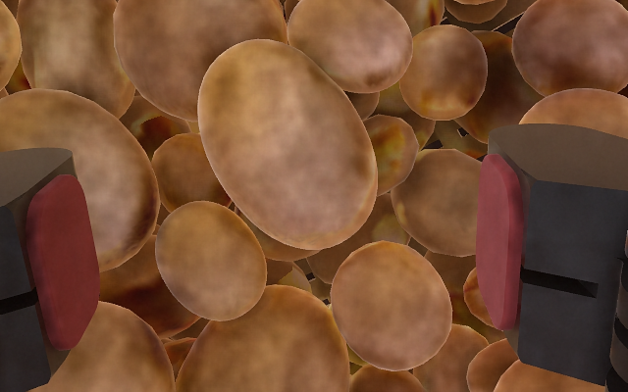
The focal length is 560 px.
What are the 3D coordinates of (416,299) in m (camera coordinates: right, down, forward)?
(0.037, 0.038, 0.203)

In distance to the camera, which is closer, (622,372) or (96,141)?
(622,372)

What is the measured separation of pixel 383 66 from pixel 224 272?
0.293 ft

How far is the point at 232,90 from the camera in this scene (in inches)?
6.78

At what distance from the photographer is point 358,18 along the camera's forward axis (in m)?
0.177

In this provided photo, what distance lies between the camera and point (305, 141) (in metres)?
0.177

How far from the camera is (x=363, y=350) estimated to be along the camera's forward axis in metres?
0.208

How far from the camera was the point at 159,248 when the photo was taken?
0.207 m

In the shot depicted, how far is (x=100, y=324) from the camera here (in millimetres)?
191

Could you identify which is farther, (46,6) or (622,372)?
(46,6)

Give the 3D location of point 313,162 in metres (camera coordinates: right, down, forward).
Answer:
(0.000, -0.011, 0.179)

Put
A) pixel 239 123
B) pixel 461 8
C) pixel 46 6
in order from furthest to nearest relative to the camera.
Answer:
pixel 461 8 > pixel 46 6 > pixel 239 123

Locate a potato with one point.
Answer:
[316,188]

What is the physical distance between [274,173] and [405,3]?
3.94 inches

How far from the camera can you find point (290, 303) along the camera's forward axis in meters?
0.225

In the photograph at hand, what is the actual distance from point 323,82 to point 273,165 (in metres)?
0.032

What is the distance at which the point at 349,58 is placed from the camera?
178mm

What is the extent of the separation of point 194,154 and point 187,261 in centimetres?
5.3
